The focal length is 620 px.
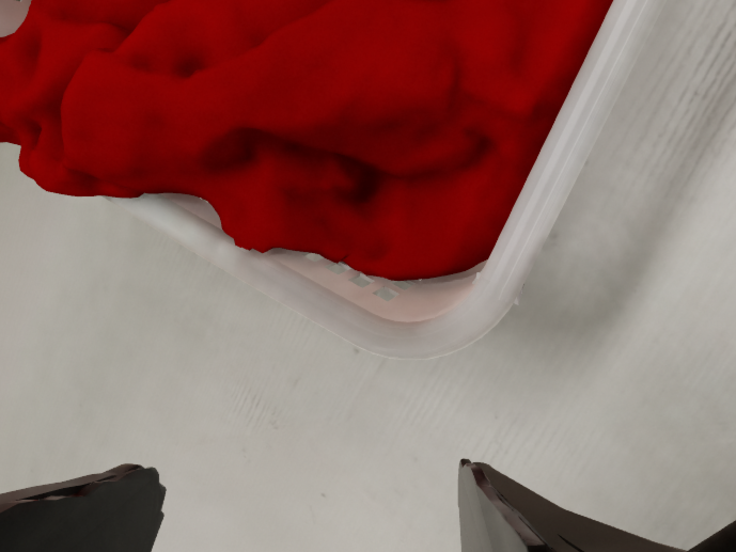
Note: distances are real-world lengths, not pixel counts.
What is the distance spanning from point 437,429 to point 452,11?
0.677 feet

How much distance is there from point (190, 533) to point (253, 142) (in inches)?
11.49

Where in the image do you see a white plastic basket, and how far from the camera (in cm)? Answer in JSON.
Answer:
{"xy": [462, 321], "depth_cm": 19.2}

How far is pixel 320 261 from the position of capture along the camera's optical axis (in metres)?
0.239

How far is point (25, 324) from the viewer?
1.543 ft

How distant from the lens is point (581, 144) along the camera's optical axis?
17.3 cm

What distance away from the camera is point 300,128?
210 millimetres

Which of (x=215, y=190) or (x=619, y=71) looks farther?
(x=215, y=190)

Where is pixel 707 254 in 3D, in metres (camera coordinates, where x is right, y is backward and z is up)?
(0.146, -0.256, 0.009)

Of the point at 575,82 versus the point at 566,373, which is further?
the point at 566,373

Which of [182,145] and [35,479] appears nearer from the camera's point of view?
[182,145]

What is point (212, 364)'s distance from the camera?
1.285 ft

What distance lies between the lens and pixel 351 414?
0.347 m

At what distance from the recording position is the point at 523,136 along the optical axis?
22.0 cm

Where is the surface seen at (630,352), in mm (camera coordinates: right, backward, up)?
(120, -274, -35)

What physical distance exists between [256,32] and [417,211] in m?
0.085

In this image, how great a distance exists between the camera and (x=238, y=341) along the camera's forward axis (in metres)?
0.381

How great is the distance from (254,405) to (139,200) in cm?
16.6
